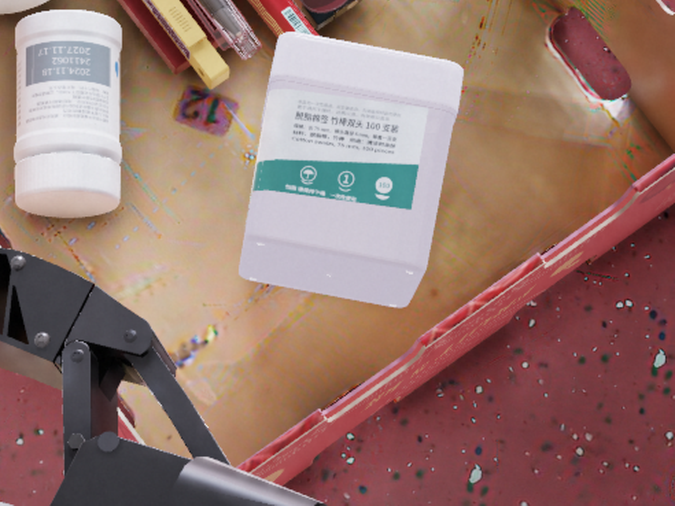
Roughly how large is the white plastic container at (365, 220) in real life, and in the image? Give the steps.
True size ≈ 6.7 cm
Edge pixels: (253, 175), (437, 209)
Size in the image = √((437 − 253)² + (209 − 175)²) = 187 px
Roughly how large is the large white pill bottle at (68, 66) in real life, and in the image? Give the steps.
True size ≈ 5.6 cm
Edge pixels: (67, 151), (69, 9)
Size in the image = √((69 − 67)² + (151 − 9)²) = 142 px
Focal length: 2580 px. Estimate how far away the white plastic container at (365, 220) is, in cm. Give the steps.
Depth = focal length × true size ÷ size in the image = 2580 × 6.7 ÷ 187 = 92.4 cm
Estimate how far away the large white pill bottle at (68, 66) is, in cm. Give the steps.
Depth = focal length × true size ÷ size in the image = 2580 × 5.6 ÷ 142 = 101.7 cm
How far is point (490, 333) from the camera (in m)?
0.987
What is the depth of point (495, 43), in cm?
102.5
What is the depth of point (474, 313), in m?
0.899
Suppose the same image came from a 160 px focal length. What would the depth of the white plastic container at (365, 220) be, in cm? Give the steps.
Depth = focal length × true size ÷ size in the image = 160 × 6.7 ÷ 187 = 5.7 cm
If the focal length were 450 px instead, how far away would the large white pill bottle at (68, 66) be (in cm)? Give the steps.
Depth = focal length × true size ÷ size in the image = 450 × 5.6 ÷ 142 = 17.7 cm
